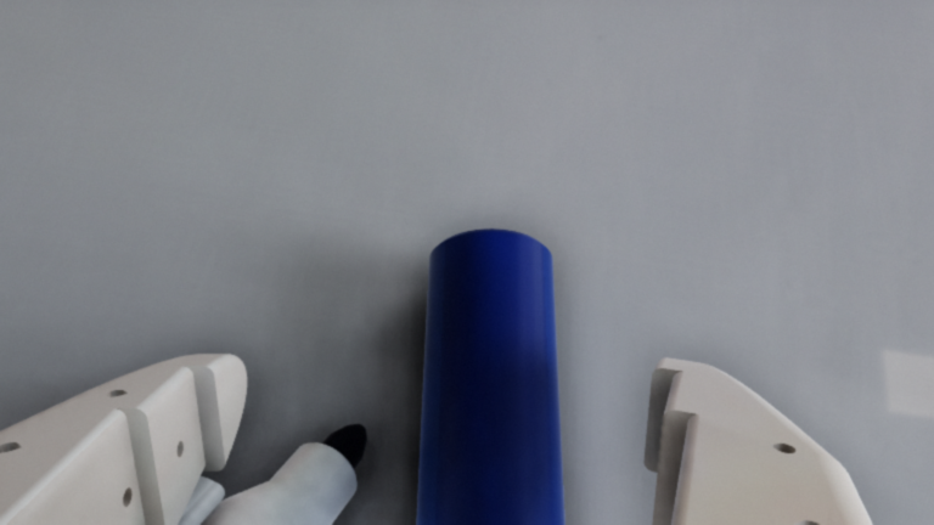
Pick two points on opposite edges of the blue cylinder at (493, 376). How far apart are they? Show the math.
True size ≈ 1.6 cm
Opposite edges: (423, 376), (558, 376)
Size in pixels = 558 − 423 = 135 px
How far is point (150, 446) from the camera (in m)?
0.06
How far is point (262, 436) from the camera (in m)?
0.09
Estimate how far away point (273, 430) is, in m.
0.09
